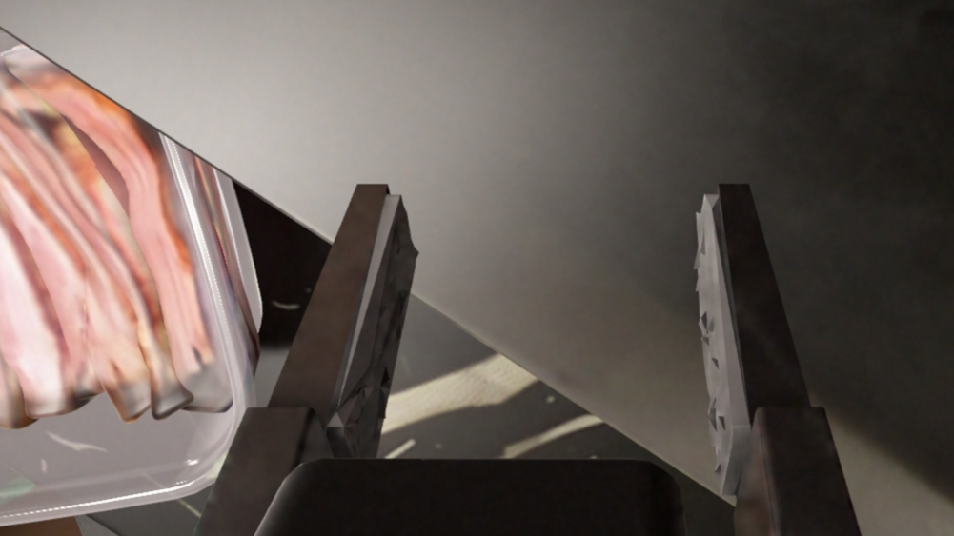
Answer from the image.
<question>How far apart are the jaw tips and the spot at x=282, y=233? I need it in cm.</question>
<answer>26.4 cm.</answer>
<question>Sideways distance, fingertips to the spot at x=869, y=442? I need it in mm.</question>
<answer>Right by 78 mm.</answer>
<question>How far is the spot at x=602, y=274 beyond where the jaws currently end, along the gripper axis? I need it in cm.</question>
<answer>6.1 cm.</answer>
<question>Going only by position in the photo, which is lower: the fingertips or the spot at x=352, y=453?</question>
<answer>The spot at x=352, y=453.</answer>
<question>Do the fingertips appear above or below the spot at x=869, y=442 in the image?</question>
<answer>Above.</answer>
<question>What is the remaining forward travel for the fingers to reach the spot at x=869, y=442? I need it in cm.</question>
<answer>3.4 cm.</answer>
